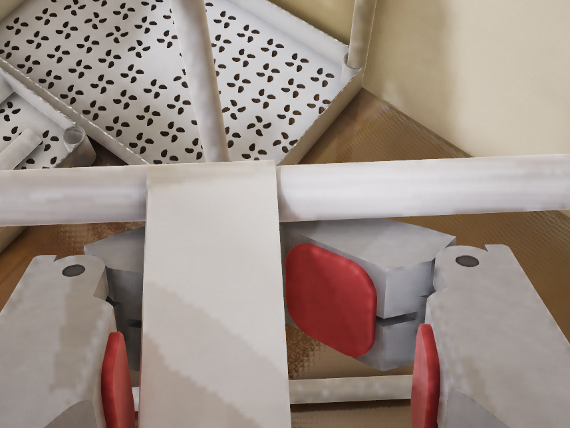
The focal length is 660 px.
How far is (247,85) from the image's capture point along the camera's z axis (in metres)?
0.592

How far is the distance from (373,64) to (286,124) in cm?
9.2

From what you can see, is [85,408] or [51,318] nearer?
[85,408]

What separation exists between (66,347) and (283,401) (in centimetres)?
5.1

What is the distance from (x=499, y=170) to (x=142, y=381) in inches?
4.31

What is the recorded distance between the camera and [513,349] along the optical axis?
0.464ft

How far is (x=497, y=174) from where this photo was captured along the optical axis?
0.184 metres

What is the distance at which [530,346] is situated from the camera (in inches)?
5.61

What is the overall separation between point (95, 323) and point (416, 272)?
0.083 meters

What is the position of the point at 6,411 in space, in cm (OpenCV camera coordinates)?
(-5.4, 3.8, 12.6)

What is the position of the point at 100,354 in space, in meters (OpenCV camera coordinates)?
(-0.040, 0.031, 0.143)

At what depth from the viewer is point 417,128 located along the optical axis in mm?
577

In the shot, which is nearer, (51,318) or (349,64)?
(51,318)

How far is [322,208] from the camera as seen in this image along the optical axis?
18.3cm

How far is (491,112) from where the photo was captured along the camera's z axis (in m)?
0.520

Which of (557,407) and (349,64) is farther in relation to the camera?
(349,64)

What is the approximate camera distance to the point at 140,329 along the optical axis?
182 millimetres
